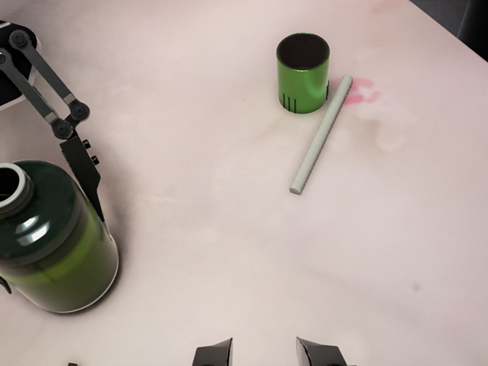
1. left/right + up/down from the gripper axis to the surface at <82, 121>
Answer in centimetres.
9.5 centimetres left, 9.6 centimetres up
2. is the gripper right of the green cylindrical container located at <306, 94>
no
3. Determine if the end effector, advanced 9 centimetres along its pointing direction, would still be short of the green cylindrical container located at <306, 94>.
yes
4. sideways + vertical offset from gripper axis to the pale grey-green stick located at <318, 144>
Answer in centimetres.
4.1 centimetres right, 8.7 centimetres up
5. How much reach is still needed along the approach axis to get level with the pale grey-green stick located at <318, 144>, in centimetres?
14.8 centimetres
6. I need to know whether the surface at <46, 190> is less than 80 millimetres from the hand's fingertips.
no
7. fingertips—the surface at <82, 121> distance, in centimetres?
15.3 centimetres
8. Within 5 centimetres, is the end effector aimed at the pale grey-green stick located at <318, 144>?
no
